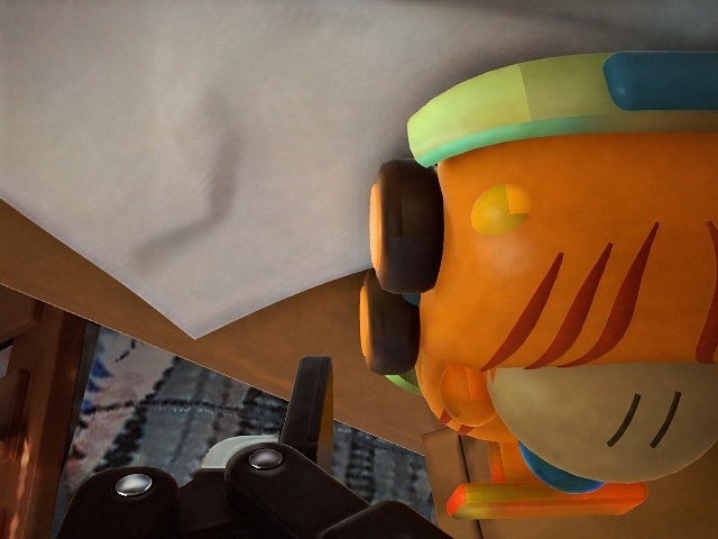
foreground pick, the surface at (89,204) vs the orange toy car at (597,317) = orange toy car at (597,317)
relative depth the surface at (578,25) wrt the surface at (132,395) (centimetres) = -95
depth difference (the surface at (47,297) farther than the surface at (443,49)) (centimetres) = 7
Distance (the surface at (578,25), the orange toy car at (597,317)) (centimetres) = 5
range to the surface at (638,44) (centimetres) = 13
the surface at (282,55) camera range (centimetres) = 13
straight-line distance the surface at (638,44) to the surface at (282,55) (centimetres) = 6
